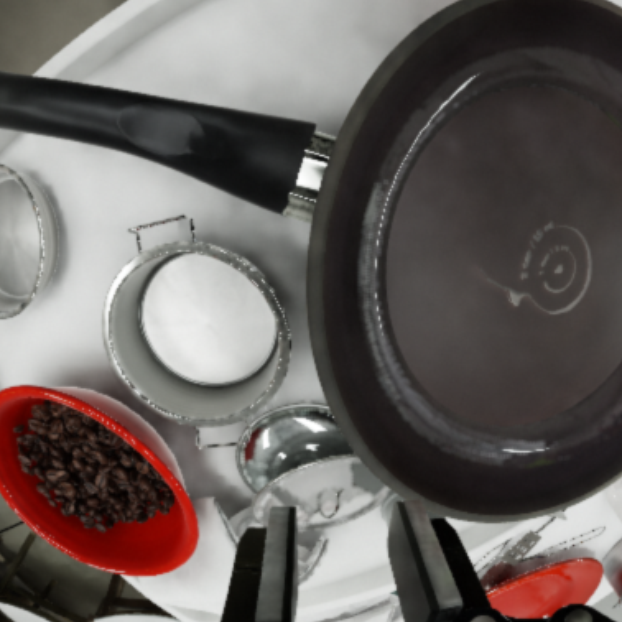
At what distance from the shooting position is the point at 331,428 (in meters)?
0.230

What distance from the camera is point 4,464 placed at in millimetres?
204

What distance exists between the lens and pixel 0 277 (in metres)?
0.208

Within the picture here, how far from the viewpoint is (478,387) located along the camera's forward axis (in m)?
0.229

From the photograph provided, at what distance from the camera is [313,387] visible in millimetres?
233

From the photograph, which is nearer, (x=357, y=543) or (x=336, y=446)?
(x=336, y=446)

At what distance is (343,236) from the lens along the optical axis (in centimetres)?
18.2

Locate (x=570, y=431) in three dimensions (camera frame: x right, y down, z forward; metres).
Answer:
(0.192, 0.097, 0.237)

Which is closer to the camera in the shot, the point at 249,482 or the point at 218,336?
the point at 218,336

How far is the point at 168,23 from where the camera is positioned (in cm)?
16.6

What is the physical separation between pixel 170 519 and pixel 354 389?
0.174 metres

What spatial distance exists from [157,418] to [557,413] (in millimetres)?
280

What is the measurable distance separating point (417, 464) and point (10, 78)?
0.923 feet

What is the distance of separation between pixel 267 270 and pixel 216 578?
20.4 centimetres

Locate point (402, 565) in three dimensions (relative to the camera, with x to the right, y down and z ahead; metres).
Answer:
(0.022, 0.063, 0.079)

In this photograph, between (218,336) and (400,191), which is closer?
(400,191)

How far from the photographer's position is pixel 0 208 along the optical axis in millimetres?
195
